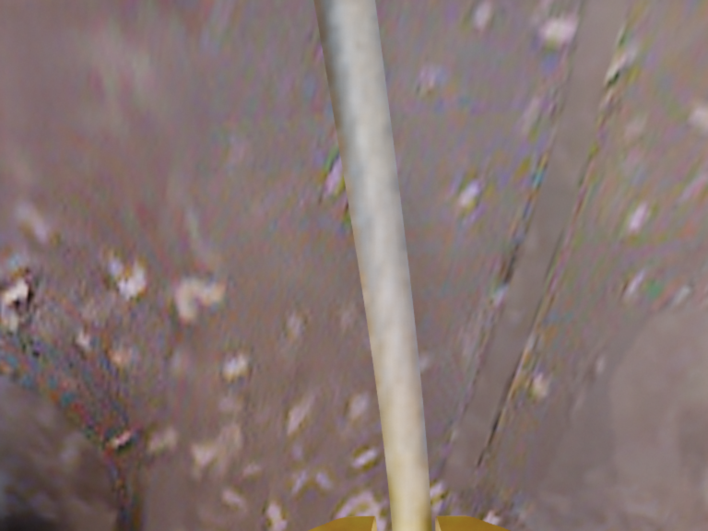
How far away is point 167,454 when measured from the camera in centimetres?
20.7

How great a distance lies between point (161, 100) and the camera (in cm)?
17.0

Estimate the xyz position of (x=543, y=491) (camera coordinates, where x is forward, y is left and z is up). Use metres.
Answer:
(0.211, -0.065, -0.077)

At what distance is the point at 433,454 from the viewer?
209 millimetres

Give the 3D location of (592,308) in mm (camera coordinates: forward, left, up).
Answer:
(191, -74, -13)

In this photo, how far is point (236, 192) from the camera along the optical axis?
180 millimetres

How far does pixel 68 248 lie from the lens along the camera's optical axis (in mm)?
183

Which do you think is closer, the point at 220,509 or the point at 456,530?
the point at 456,530

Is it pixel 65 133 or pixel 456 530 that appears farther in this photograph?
pixel 65 133

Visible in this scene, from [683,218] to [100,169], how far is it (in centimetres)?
16.9

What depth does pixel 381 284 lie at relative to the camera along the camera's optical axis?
6.9 centimetres

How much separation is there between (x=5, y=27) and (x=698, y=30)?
0.18 meters

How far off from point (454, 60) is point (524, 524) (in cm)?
15.7

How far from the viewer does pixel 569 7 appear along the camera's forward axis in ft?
0.54

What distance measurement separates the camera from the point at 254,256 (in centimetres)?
18.7

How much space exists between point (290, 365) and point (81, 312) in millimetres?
67

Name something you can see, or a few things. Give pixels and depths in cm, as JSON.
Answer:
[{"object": "thin white stick", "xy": [405, 453], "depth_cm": 8.0}]

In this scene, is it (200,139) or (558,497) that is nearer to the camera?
(200,139)
